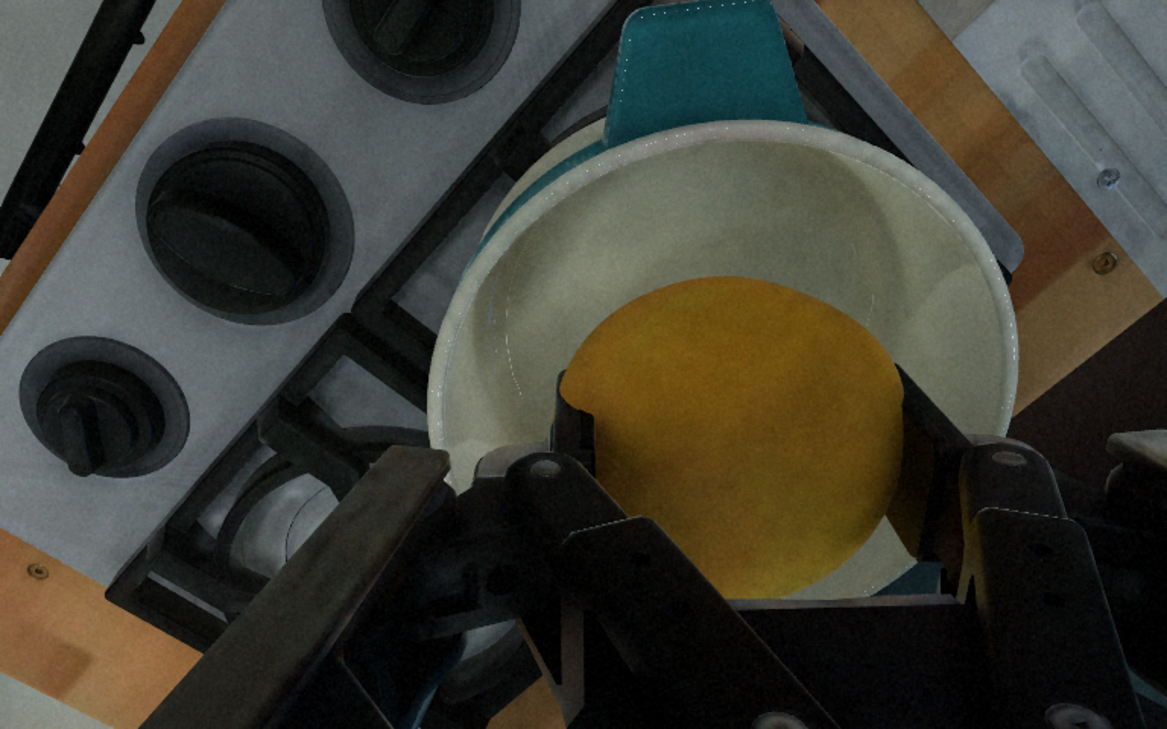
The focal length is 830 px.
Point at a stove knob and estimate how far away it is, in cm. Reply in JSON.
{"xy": [224, 199], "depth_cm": 22.0}
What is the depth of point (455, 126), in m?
0.226
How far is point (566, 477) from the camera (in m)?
0.116
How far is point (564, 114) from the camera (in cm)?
22.6
